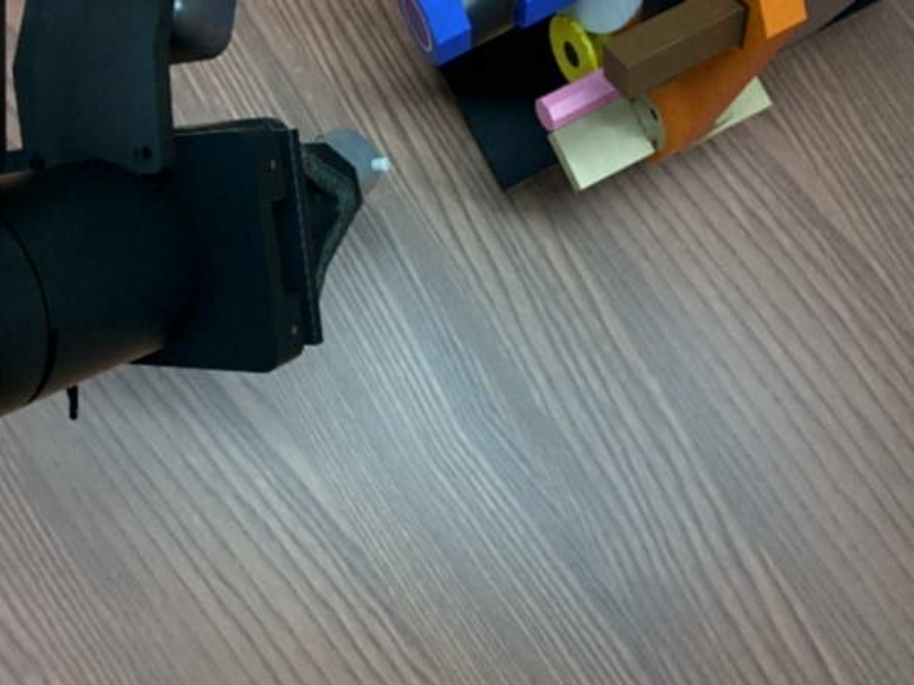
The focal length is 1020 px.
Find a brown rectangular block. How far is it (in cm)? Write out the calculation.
Location: (699, 31)
Edge pixels: (660, 15), (687, 68)
Apparent size = sqrt((687 - 660)**2 + (68 - 15)**2) = 59 px
Physical size ~ 1.9 cm
Distance = focal length * physical size / apparent size = 1020 * 1.9 / 59 = 32.8 cm
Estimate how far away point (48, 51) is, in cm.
27.9
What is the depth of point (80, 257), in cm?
24.4
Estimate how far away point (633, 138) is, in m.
0.414
